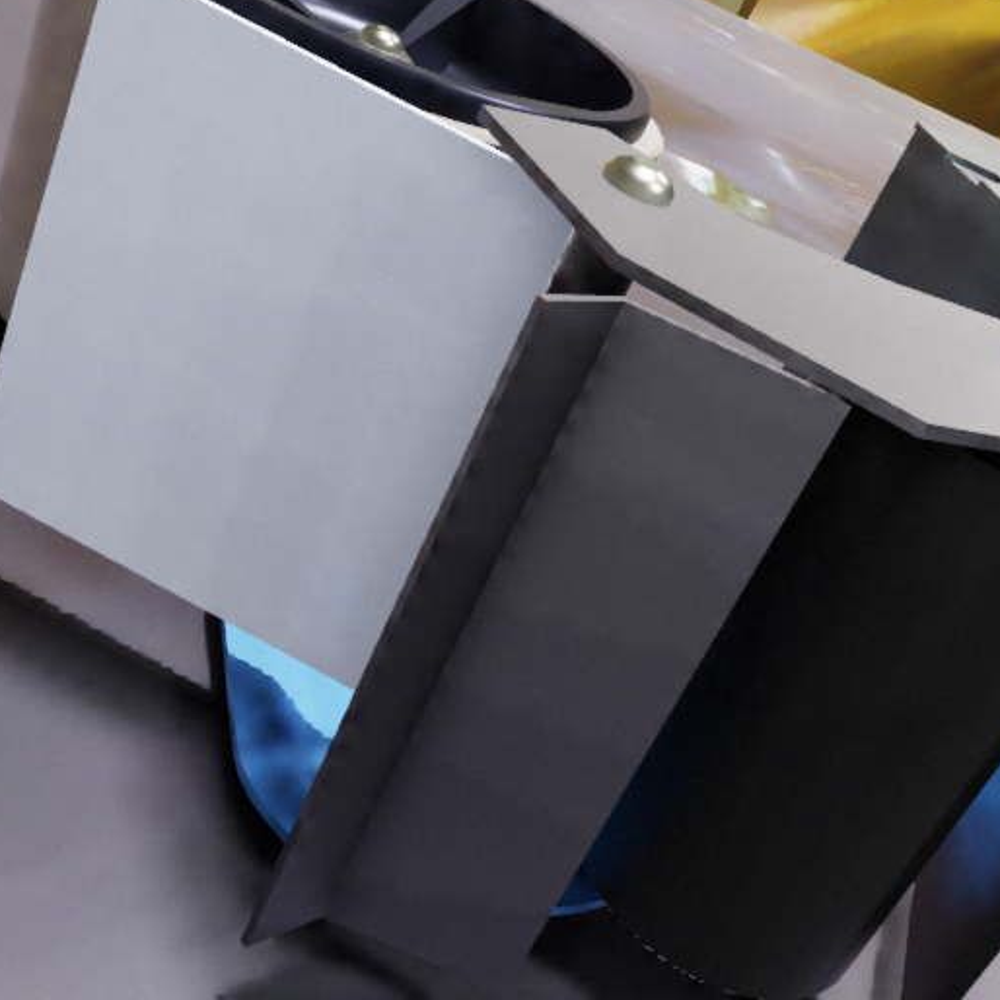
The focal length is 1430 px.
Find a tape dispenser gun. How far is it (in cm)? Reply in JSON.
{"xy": [981, 413], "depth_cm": 10.2}
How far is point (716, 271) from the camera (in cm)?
10.4
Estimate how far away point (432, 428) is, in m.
0.131
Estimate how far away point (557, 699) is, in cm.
11.0
